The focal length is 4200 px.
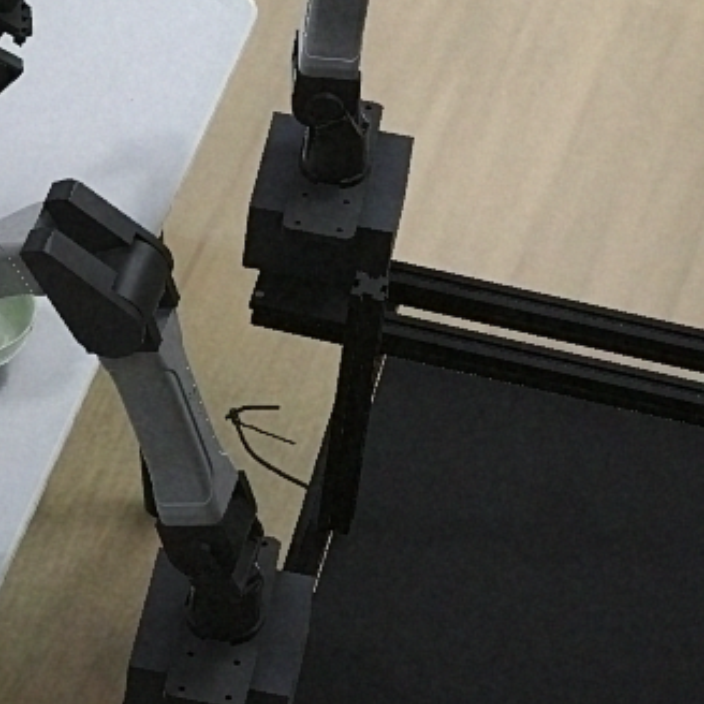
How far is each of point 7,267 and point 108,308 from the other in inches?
3.62

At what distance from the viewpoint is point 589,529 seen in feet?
12.847

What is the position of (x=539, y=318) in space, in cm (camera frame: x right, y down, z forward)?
(18.2, -3.2, 408.1)

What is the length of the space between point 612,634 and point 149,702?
0.464 meters

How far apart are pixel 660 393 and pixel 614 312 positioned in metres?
0.114

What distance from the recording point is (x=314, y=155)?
4010 millimetres

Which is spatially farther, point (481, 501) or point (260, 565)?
point (481, 501)

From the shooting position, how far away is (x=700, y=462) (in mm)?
3991

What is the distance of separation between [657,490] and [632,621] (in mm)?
169

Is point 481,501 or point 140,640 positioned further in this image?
point 481,501

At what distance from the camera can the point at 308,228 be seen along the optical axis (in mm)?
3981

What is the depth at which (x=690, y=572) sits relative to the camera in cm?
389.1

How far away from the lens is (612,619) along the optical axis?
384.0 centimetres

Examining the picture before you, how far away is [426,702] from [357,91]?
0.592 m

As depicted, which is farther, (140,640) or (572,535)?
(572,535)

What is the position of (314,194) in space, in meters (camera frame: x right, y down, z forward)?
(-0.036, -0.151, 4.016)

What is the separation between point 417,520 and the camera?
3.901m

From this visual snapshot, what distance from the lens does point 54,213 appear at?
3379 millimetres

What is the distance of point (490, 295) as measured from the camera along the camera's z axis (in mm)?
4096

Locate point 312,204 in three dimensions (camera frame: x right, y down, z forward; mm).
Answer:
(-38, -140, 4005)

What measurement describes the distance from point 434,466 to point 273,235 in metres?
0.278
